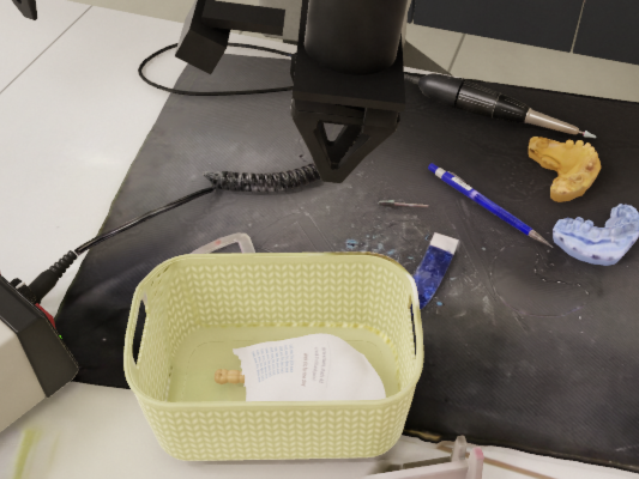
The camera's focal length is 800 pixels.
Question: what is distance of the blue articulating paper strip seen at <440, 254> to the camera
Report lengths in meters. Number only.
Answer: 0.628

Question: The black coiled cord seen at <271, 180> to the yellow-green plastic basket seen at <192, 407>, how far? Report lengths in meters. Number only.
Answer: 0.269

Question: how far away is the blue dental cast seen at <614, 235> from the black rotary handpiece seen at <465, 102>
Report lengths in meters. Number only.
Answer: 0.205

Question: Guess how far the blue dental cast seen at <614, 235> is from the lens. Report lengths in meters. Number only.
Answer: 0.613

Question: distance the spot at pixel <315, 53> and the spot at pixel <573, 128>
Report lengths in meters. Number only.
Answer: 0.347

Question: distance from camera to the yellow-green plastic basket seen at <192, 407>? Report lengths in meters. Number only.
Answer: 0.455

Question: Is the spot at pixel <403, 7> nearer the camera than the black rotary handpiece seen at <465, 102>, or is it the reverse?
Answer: spot at pixel <403, 7>

